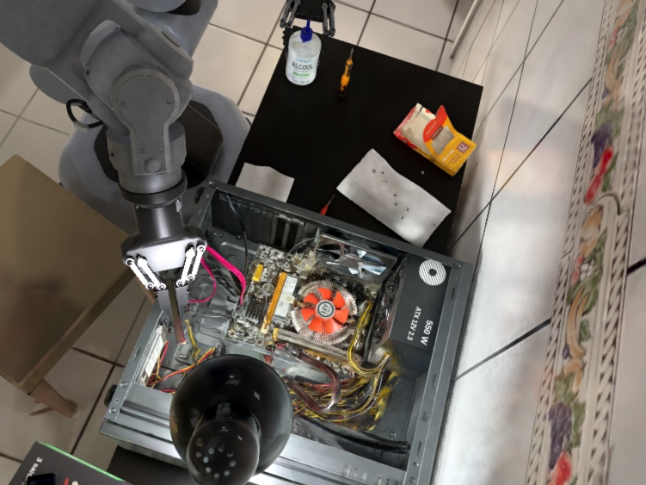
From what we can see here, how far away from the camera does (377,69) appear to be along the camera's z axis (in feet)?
4.114

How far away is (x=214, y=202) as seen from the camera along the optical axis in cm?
95.7

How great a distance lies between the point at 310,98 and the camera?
3.942 ft

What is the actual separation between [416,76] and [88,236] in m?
0.801

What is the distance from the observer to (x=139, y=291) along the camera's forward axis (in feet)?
5.863

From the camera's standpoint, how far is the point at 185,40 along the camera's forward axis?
1148mm

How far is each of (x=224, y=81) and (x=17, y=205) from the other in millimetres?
954

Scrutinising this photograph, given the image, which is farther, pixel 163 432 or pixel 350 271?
pixel 350 271

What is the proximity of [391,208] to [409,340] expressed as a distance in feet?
1.056

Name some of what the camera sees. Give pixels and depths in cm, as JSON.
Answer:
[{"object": "white paper towel", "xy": [403, 211], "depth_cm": 109.8}, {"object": "white alcohol bottle", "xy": [298, 51], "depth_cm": 112.7}, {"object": "cotton swab box", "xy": [420, 132], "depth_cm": 120.6}, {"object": "black desk lamp", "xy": [255, 417], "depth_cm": 53.9}]

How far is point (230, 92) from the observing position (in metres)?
2.111

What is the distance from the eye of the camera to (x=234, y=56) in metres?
2.174

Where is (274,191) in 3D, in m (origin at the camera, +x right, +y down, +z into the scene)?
(-0.087, -0.092, 1.104)

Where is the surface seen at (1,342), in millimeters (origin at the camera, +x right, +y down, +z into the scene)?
(-662, 205, 1254)

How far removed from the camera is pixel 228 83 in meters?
2.125

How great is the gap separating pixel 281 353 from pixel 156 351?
7.86 inches

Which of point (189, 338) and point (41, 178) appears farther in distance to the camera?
point (41, 178)

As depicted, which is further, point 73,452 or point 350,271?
point 73,452
